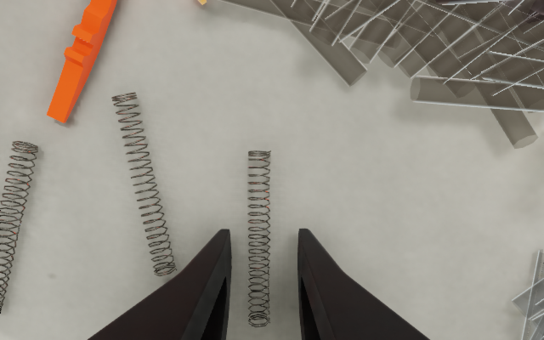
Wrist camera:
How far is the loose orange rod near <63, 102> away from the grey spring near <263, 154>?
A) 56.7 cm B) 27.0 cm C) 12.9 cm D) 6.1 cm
D)

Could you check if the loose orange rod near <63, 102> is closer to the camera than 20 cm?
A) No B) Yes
B)

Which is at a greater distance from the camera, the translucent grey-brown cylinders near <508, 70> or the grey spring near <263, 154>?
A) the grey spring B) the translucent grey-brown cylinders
A)

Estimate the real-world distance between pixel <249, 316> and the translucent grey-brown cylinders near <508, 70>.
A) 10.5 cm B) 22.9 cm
A)

